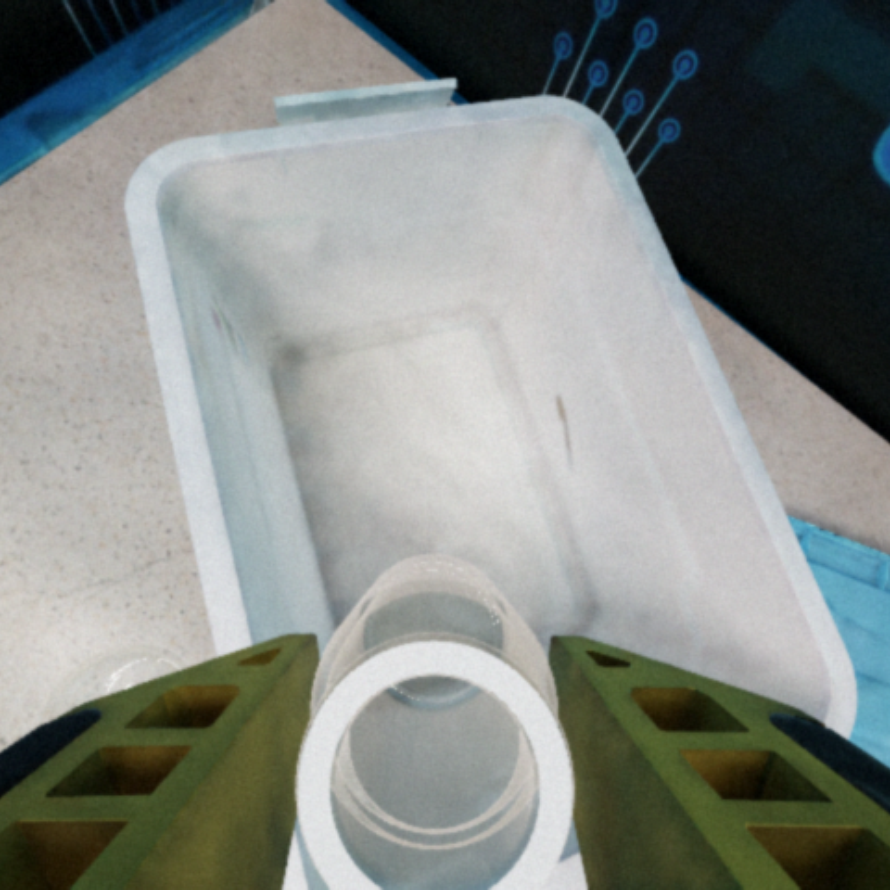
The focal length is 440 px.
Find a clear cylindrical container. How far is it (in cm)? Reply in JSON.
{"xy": [406, 688], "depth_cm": 12.3}
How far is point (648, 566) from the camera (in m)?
0.273
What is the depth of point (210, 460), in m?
0.167
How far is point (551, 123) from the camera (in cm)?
23.2
